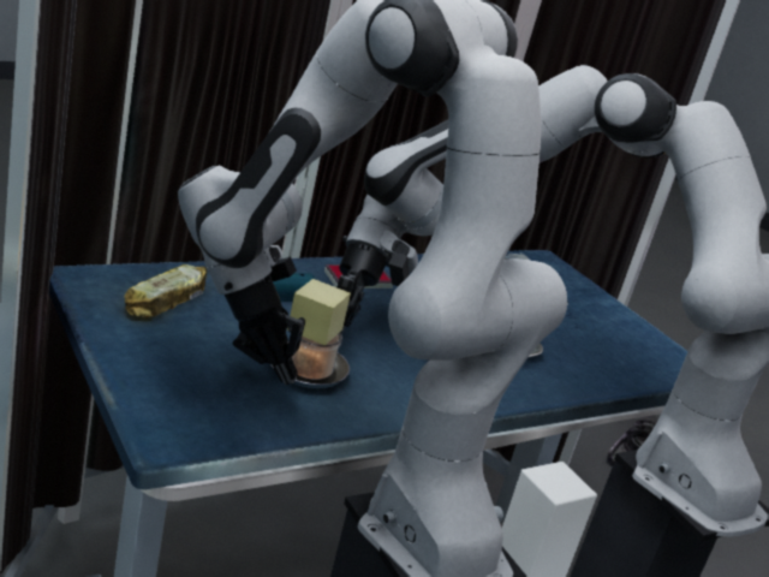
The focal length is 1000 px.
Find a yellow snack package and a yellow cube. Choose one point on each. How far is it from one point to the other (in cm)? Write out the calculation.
Yellow snack package: pixel (184, 285), depth ≈ 176.8 cm
Yellow cube: pixel (322, 325), depth ≈ 160.5 cm
Difference in the image plane ≈ 26.1 cm
Depth difference = 176.8 − 160.5 = 16.3 cm
Straight-line distance = √(difference in the image plane² + depth difference²) = √(26.1² + 16.3²) = 30.8 cm
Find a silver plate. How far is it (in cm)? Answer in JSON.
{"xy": [341, 363], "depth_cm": 169.7}
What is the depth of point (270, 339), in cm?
153.1
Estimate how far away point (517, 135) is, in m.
1.136
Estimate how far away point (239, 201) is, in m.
1.328
